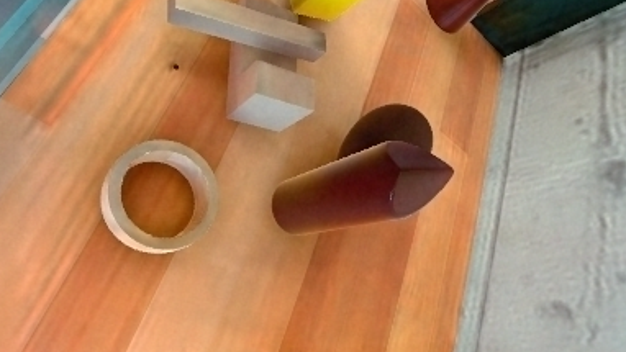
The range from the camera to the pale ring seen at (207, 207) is 15 cm.
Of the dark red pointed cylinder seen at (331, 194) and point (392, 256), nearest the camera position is the dark red pointed cylinder seen at (331, 194).
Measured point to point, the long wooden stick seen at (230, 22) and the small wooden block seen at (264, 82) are 3 cm apart.
